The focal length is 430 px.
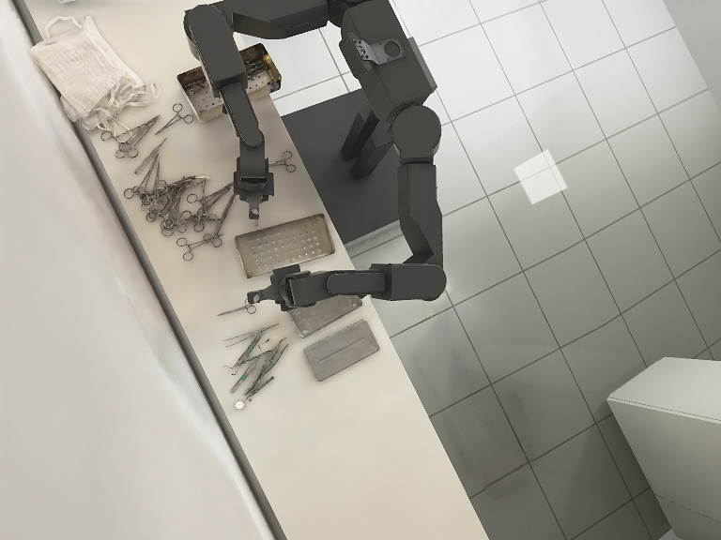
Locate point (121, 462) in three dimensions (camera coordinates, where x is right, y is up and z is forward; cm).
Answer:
(-28.7, -23.2, 51.5)

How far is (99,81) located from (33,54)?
158 mm

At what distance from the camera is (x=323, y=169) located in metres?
1.825

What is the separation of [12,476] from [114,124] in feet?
3.548

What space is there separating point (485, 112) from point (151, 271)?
1882 mm

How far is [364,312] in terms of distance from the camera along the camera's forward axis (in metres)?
1.259

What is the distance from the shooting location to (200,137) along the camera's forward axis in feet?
3.992

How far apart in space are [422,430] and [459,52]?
2.019 meters

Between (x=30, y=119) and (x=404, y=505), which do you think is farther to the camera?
(x=404, y=505)

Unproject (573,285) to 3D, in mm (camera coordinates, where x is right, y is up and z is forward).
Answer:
(1148, -84, 2317)

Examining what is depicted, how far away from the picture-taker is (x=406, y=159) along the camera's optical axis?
1.033 metres

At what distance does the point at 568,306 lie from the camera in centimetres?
229.4

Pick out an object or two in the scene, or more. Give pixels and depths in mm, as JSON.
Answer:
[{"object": "grey metal tray lid", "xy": [321, 361], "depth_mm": 1202}, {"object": "perforated steel cassette lid", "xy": [249, 270], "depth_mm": 1199}]

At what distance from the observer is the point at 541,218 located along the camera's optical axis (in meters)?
2.325

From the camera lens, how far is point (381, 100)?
1.052 meters

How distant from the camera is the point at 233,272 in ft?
3.906

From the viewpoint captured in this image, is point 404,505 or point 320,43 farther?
point 320,43

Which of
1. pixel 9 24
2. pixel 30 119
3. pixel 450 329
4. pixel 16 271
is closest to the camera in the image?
pixel 16 271
